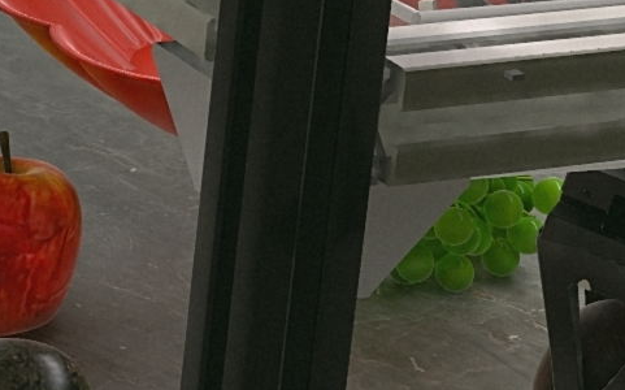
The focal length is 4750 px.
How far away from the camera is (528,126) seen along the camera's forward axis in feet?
3.769

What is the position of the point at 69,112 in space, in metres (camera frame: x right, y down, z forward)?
(-0.115, -0.039, 2.248)

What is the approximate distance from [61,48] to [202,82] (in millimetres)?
757

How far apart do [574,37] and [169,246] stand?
94.2 cm

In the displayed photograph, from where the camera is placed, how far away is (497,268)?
6.853 ft

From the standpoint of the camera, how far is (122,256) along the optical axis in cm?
208.1

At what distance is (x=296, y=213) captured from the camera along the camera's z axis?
1.116m

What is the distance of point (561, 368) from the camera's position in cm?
169.6

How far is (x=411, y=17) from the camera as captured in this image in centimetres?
115.0

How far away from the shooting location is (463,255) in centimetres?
206.7

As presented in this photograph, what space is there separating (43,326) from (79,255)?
0.283 feet

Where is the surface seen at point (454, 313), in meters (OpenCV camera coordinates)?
(0.061, 0.051, 2.055)

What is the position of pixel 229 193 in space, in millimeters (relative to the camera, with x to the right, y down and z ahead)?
(-20, 0, 1132)

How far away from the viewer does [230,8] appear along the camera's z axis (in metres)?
1.114

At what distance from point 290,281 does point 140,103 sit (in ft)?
2.544

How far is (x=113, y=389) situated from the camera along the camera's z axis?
1.942 m

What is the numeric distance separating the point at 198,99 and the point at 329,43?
0.132 feet
